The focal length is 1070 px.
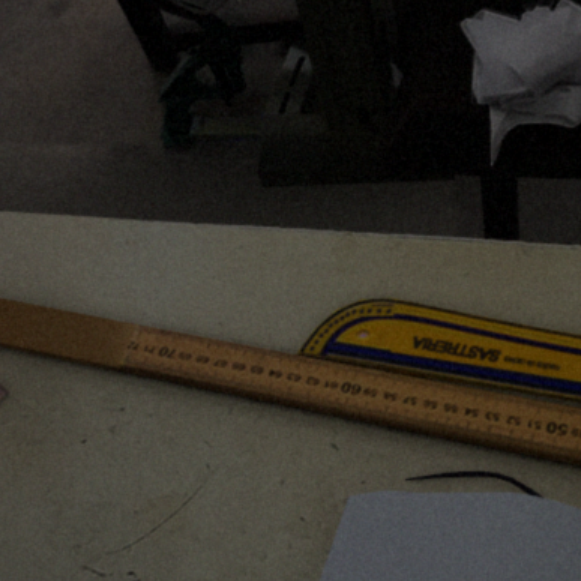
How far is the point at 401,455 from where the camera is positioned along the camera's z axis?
0.506 m

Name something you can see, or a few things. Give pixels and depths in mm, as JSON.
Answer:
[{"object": "long wooden ruler", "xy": [153, 347], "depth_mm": 566}, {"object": "green press", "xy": [231, 110], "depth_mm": 2092}]

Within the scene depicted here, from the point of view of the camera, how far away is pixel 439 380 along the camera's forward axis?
20.73 inches

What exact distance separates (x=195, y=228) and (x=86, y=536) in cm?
19.2

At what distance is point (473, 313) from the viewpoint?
547 mm

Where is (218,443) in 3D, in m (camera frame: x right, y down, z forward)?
(-0.036, 0.076, 0.530)

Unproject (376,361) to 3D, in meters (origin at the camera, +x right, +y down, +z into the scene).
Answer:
(0.043, 0.035, 0.537)

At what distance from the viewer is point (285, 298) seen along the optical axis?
1.892 feet

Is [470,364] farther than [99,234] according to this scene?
No

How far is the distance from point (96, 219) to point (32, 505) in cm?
18.5

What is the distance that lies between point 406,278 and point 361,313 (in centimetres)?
3.3

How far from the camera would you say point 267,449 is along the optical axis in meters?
0.522

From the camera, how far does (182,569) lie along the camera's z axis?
1.617ft

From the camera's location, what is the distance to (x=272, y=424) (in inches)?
20.89

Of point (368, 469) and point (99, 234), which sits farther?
point (99, 234)

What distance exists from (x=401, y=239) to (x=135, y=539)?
8.39 inches

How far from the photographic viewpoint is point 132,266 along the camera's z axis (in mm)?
612
